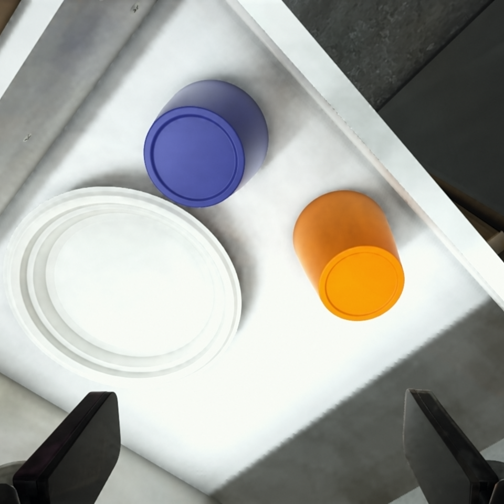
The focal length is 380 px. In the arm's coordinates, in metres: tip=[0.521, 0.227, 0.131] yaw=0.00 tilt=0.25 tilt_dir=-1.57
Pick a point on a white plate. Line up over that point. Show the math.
White plate: at (132, 263)
Spot straight below the gripper: (268, 216)
Gap right in the image: about -0.105 m
Gap up in the image: about -0.033 m
Image right, in the arm's axes = (cos(yaw), sin(yaw)) = (cos(0.00), sin(0.00)) = (1.000, 0.000)
Image up, in the arm's axes = (-sin(yaw), cos(yaw)) = (0.000, 1.000)
Move = gap right * image right + gap up * image up = -0.105 * (1.000, 0.000) + (-0.033) * (0.000, 1.000) = (-0.105, -0.033) m
Goal = tip + move = (0.521, 0.227) + (-0.105, -0.033) = (0.416, 0.194) m
Length of the move = sqrt((-0.105)^2 + (-0.033)^2) = 0.110 m
Lined up to begin with (within 0.02 m)? 0.110 >= 0.02, so no
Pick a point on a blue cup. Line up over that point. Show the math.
Blue cup: at (217, 131)
Spot straight below the gripper: (268, 216)
Gap right in the image: about -0.025 m
Gap up in the image: about 0.072 m
Image right, in the arm's axes = (cos(yaw), sin(yaw)) = (cos(0.00), sin(0.00)) = (1.000, 0.000)
Image up, in the arm's axes = (-sin(yaw), cos(yaw)) = (0.000, 1.000)
Move = gap right * image right + gap up * image up = -0.025 * (1.000, 0.000) + 0.072 * (0.000, 1.000) = (-0.025, 0.072) m
Goal = tip + move = (0.521, 0.227) + (-0.025, 0.072) = (0.496, 0.299) m
Length of the move = sqrt((-0.025)^2 + 0.072^2) = 0.076 m
Lined up to begin with (within 0.02 m)? 0.076 >= 0.02, so no
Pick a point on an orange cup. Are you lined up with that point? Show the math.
Orange cup: at (360, 240)
Spot straight below the gripper: (268, 216)
Gap right in the image: about 0.054 m
Gap up in the image: about 0.010 m, ignoring height (the point only appears below the landing spot because of the viewpoint)
Image right, in the arm's axes = (cos(yaw), sin(yaw)) = (cos(0.00), sin(0.00)) = (1.000, 0.000)
Image up, in the arm's axes = (-sin(yaw), cos(yaw)) = (0.000, 1.000)
Move = gap right * image right + gap up * image up = 0.054 * (1.000, 0.000) + 0.010 * (0.000, 1.000) = (0.054, 0.010) m
Goal = tip + move = (0.521, 0.227) + (0.054, 0.010) = (0.575, 0.237) m
Length of the move = sqrt(0.054^2 + 0.010^2) = 0.055 m
Lined up (within 0.02 m)? 0.055 >= 0.02, so no
